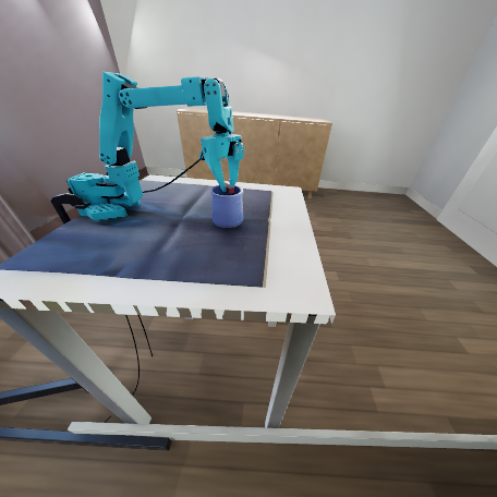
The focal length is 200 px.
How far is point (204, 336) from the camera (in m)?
1.01
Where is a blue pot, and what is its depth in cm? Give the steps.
Pixel: (232, 205)
Edge pixels: (211, 206), (242, 206)
Size in the image = 242 - 211 = 31 px
Real size: about 6.3 cm
Distance = focal length * real size / size in the image = 200 * 6.3 / 31 = 40.6 cm
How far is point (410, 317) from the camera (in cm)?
117.4
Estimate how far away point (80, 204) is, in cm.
41.7
